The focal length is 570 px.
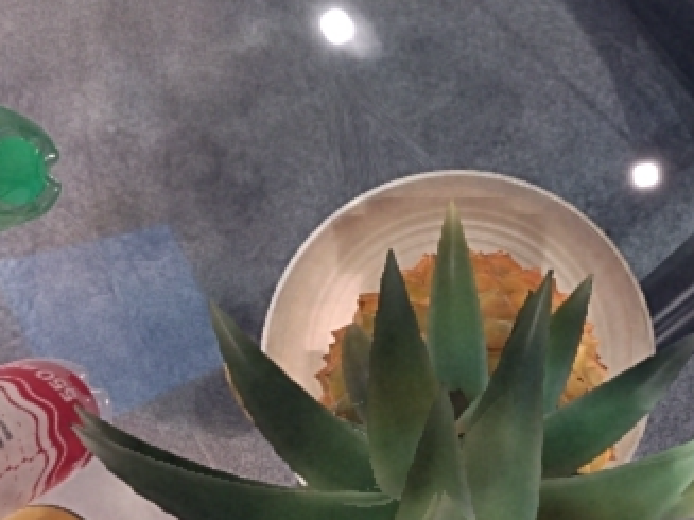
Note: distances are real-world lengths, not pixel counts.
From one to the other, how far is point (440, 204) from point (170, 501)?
225mm

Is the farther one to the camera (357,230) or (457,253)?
(357,230)

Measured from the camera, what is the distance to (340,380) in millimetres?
152

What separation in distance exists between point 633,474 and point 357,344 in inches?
2.63

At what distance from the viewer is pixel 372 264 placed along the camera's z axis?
0.299 metres

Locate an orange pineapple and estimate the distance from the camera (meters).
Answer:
(508, 378), 0.056 meters

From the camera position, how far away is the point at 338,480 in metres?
0.091

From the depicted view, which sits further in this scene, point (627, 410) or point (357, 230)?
point (357, 230)

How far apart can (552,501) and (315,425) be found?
1.57 inches

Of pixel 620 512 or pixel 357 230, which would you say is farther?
pixel 357 230

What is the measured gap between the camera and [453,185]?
278 millimetres

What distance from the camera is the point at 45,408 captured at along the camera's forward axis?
0.289 meters

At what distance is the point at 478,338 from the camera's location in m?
0.107

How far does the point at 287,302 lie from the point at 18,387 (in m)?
0.118

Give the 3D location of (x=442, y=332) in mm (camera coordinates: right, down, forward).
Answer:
(20, 14, 109)

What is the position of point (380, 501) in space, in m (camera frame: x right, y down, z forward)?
(0.007, 0.045, 0.105)

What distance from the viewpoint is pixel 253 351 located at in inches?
3.14

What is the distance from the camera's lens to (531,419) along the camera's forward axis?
2.19 inches
